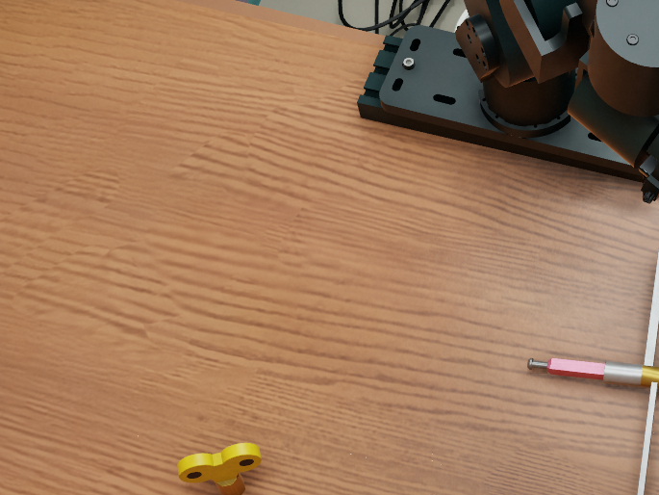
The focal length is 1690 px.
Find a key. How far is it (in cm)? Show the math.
Position in the image: (243, 460)
Edge pixels: (191, 482), (256, 466)
Size in pixels = √((256 - 191)² + (482 - 466)²) = 67 px
True size ≈ 4.1 cm
Distance = focal length · true size / size in pixels = 1690 · 4.1 / 67 = 103.4 cm
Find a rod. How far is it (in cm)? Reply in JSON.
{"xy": [646, 372], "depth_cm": 105.4}
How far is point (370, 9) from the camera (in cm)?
216.6
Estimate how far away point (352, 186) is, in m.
1.153
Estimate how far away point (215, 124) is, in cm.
118.6
